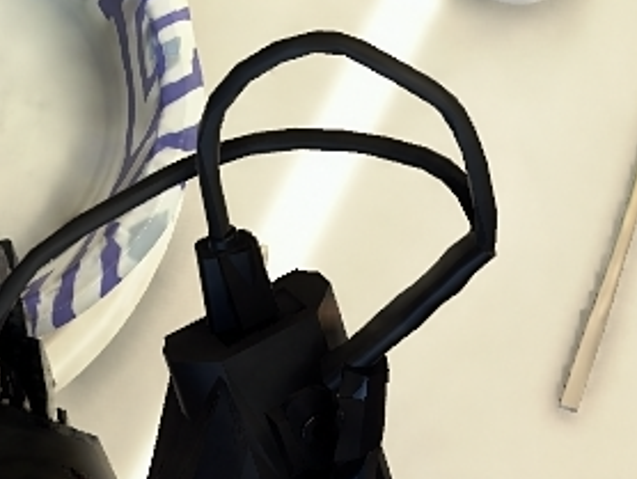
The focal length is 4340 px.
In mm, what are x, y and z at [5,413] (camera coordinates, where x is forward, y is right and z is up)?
(1097, -79, -44)

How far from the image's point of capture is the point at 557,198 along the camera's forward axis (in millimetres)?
1356

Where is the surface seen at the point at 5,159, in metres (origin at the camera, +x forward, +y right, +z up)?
(1.239, -0.089, 0.023)

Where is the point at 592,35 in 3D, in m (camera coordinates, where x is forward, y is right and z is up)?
(1.371, 0.086, 0.064)

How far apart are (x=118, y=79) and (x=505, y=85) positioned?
0.572 ft

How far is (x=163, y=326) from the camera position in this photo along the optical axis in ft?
4.388

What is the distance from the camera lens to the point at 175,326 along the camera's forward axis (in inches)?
52.67

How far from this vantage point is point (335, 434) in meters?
1.027

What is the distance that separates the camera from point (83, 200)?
123.2 cm

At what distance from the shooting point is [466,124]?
3.215 feet

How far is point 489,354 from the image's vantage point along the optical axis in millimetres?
1341

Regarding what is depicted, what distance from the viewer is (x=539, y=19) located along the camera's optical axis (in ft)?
4.501

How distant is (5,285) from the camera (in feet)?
3.357
